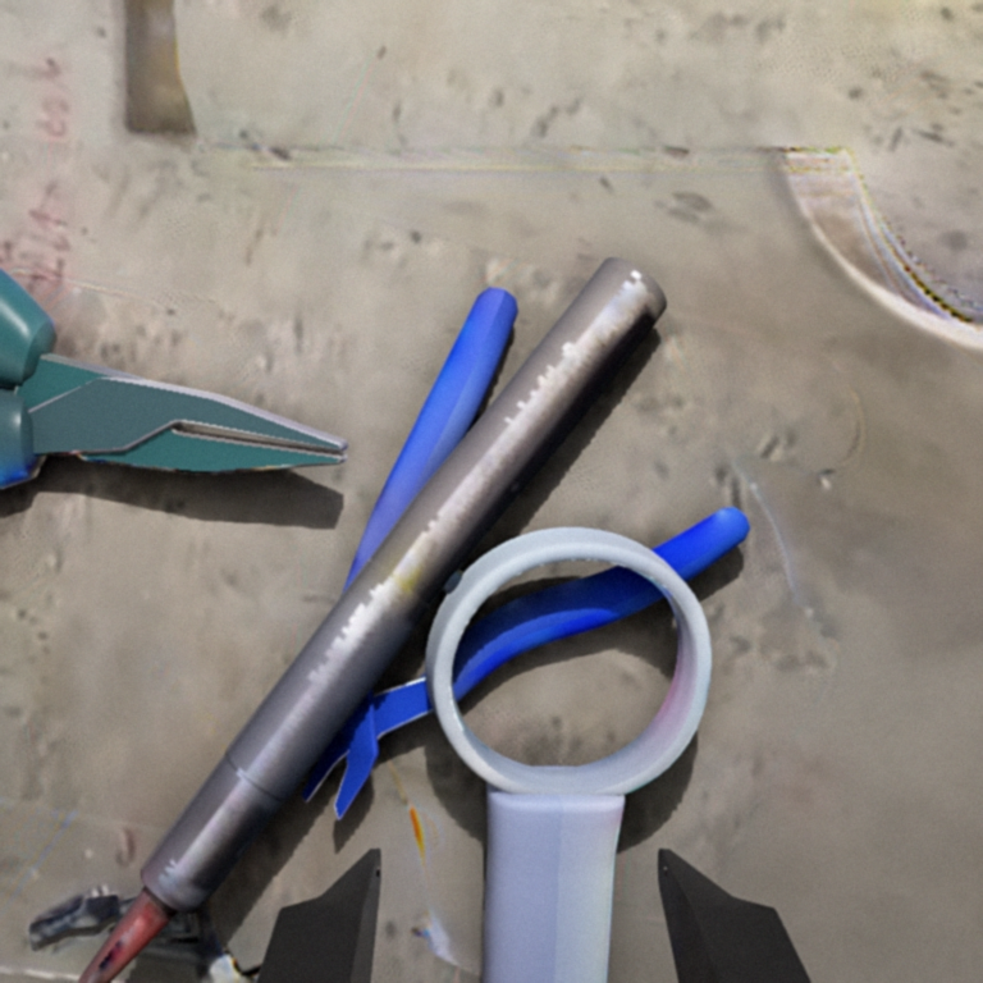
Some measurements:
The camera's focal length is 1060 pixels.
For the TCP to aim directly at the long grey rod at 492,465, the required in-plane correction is 0.6 cm to the left and 6.8 cm up.
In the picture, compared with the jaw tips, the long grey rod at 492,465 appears higher.
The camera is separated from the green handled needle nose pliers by 22.8 cm.
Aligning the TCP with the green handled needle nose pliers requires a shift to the left.
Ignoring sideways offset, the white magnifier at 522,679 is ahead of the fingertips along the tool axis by 4.5 cm.
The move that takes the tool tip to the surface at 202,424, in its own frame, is 6.7 cm to the left, 7.7 cm up and 4.4 cm forward.
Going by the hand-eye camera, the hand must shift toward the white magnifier up.
